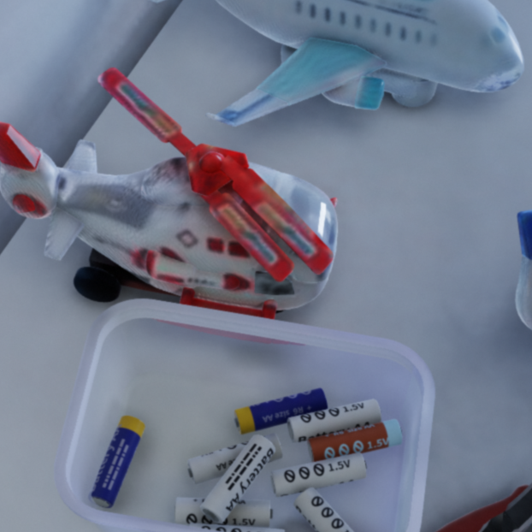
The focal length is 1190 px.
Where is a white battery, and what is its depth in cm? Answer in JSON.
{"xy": [354, 419], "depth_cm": 63.2}
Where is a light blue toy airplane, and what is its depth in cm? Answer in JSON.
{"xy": [446, 26], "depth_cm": 69.0}
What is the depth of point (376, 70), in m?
0.731
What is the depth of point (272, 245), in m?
0.586
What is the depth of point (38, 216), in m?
0.640
